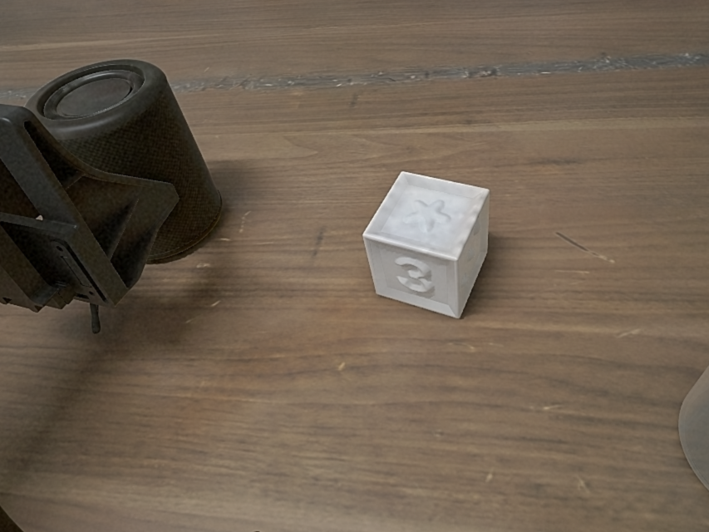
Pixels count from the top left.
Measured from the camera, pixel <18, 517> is 26.1 centimeters away.
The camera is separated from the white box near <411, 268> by 27.1 centimeters.
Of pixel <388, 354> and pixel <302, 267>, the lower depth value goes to pixel <388, 354>.
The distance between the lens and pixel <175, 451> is 26.7 centimeters.
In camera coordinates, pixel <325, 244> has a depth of 33.8 centimeters.
